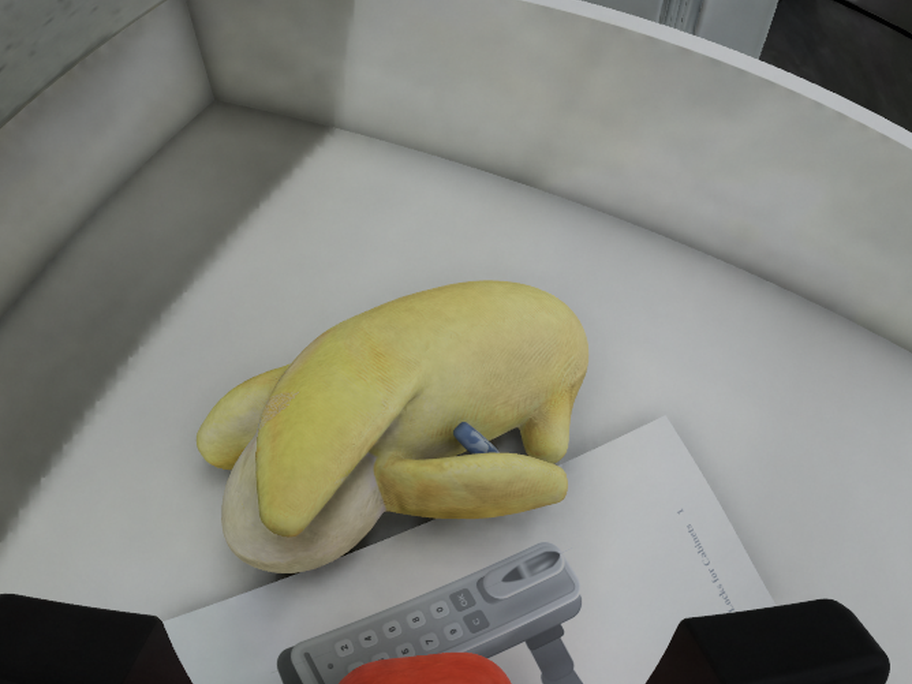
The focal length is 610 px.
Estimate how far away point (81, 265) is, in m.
0.254
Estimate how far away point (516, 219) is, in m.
0.261
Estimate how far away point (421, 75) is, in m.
0.245
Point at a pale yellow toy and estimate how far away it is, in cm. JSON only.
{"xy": [283, 430], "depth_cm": 14.2}
